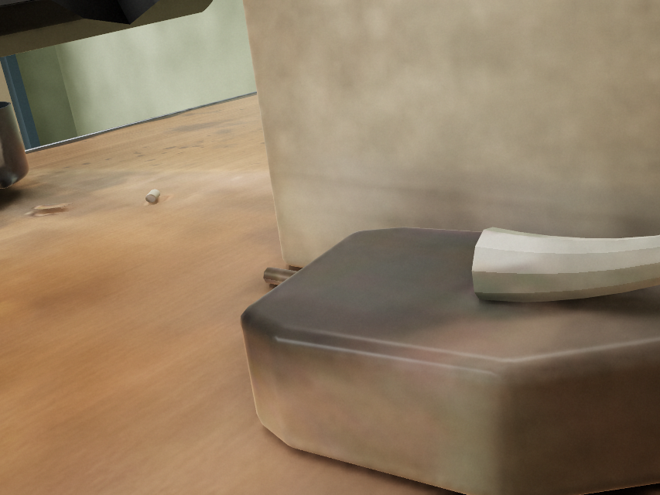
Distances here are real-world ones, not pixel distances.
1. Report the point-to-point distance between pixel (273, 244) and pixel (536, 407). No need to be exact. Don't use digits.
seven inches
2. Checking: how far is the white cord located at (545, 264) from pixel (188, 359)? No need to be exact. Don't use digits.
four inches
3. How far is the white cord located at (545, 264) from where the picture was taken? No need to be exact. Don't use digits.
five inches
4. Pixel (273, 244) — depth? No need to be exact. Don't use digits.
eleven inches
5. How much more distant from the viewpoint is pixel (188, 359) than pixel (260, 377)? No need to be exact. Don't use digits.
two inches
